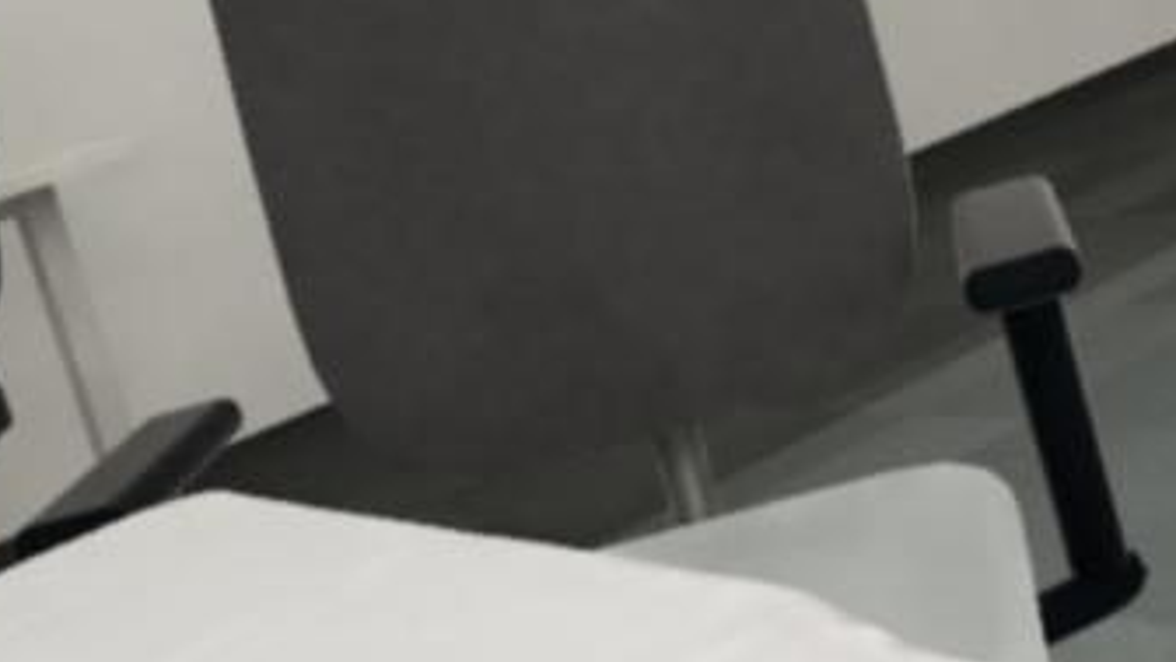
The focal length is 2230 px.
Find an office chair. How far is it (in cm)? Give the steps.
Location: (488, 75)
Opposite edges: (291, 309), (902, 139)
Span in pixels = sqrt((902 - 291)^2 + (309 - 139)^2) = 634 px
Physical span: about 45.7 cm
Depth = focal length * physical span / span in pixels = 2230 * 45.7 / 634 = 160.7 cm
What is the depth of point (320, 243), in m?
1.604
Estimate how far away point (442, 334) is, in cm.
160.0
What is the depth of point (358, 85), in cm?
160.5
